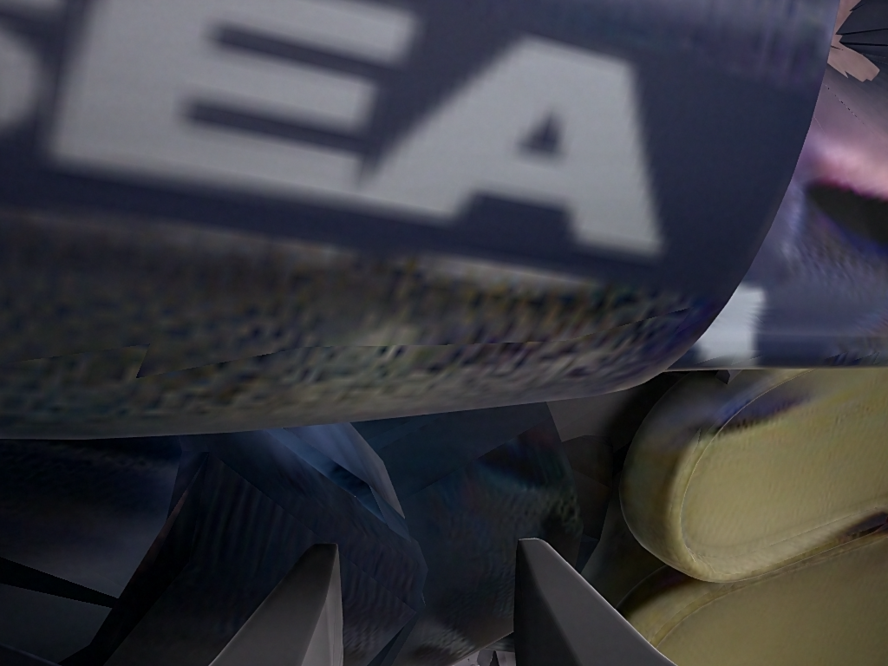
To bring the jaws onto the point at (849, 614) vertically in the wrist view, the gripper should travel 7 inches down.
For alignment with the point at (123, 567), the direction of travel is left.
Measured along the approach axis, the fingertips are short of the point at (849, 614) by 8 inches.
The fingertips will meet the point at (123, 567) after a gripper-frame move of 2 inches left, 2 inches down and 3 inches forward.
